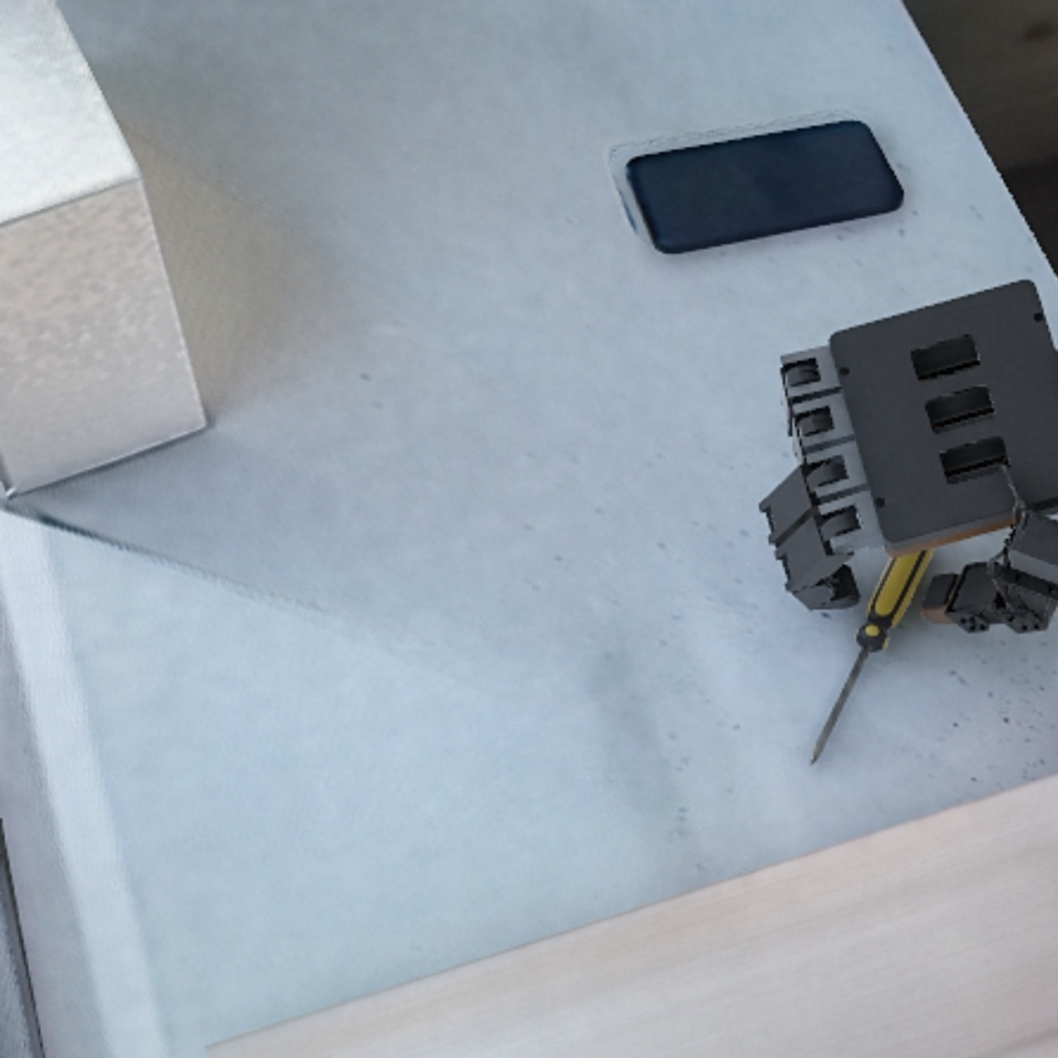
what is distance of the black phone to the camera
Round it. Reply in plain English. About 1.6m from the camera.
What's the real length of the black phone, longest dimension? Round it. Reply in plain English. I'd guess 0.2m.
